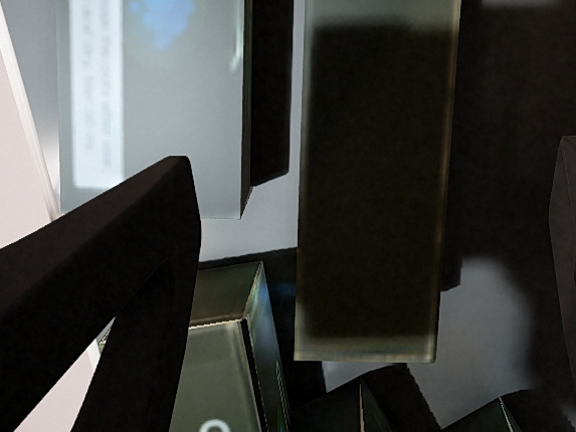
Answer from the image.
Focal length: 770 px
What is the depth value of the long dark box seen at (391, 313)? 0.184 m
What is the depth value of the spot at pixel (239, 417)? 0.188 m
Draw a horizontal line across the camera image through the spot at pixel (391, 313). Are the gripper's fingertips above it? yes
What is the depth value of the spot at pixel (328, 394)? 0.231 m
